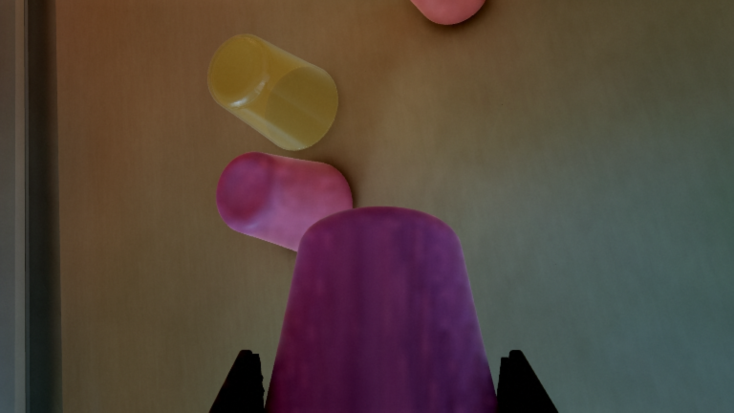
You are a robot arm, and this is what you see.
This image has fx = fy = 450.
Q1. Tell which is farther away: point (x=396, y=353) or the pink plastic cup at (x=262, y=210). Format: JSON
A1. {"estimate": "pink plastic cup at (x=262, y=210)"}

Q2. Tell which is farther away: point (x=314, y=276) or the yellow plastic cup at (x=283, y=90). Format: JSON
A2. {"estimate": "yellow plastic cup at (x=283, y=90)"}

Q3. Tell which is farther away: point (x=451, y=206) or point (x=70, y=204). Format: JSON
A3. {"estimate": "point (x=70, y=204)"}

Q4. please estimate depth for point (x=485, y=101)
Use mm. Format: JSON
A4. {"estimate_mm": 322}

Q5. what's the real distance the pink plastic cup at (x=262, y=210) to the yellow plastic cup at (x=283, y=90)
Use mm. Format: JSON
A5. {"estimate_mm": 92}

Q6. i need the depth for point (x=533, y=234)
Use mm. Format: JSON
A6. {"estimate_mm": 296}

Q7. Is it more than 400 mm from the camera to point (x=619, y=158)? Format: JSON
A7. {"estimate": false}

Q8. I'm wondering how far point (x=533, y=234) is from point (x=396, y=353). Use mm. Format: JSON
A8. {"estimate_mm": 213}

